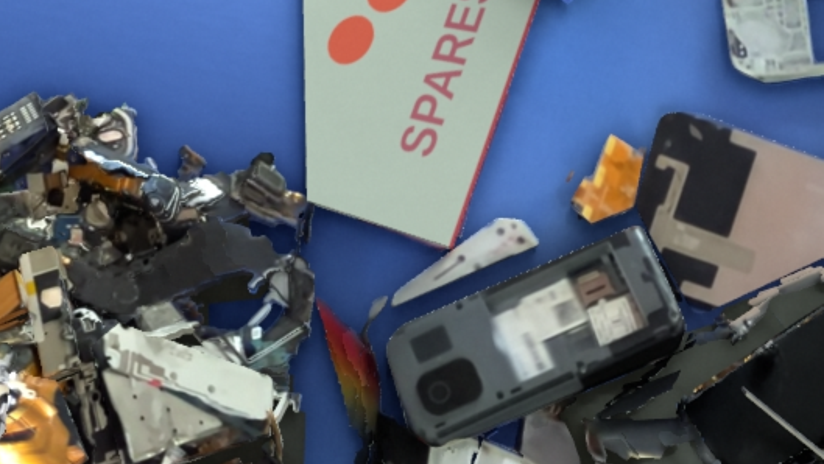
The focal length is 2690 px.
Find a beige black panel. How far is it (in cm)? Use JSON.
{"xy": [732, 224], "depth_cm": 108.3}
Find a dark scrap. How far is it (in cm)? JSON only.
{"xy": [639, 422], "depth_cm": 103.3}
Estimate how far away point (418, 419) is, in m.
1.062
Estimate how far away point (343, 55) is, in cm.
111.5
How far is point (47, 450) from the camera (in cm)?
101.8
